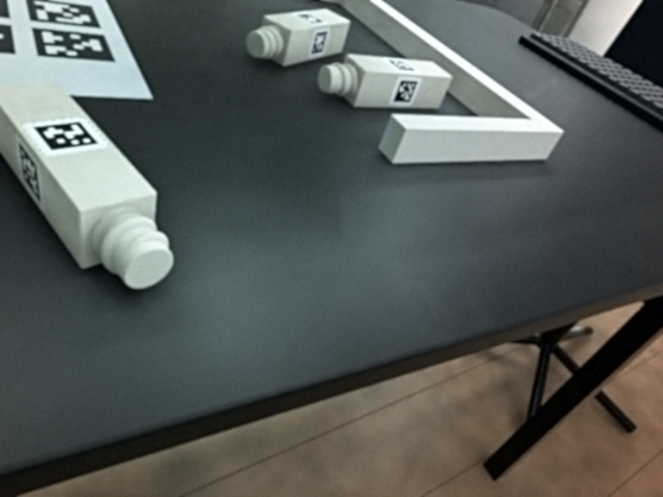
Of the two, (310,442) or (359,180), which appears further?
(310,442)

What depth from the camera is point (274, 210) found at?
271 millimetres

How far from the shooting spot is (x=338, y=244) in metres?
0.264

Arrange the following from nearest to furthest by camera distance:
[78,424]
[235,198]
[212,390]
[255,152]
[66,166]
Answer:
1. [78,424]
2. [212,390]
3. [66,166]
4. [235,198]
5. [255,152]

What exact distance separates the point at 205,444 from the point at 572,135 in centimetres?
79.3

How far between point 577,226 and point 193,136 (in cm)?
27.9

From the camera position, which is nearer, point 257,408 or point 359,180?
point 257,408

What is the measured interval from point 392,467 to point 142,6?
0.900 m

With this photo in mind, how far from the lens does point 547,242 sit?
0.330 metres

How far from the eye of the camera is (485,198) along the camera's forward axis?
0.354 metres

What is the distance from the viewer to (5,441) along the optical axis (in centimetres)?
14.7

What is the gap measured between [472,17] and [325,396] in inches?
32.79

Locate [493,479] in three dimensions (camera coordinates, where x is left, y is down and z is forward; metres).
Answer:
(-0.338, 0.482, 1.020)

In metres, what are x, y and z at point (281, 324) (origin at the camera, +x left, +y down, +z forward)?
(0.021, 0.033, 0.211)

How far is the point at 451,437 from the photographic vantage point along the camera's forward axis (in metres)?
1.073

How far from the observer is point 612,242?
14.05 inches

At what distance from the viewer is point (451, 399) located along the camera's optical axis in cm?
115.2
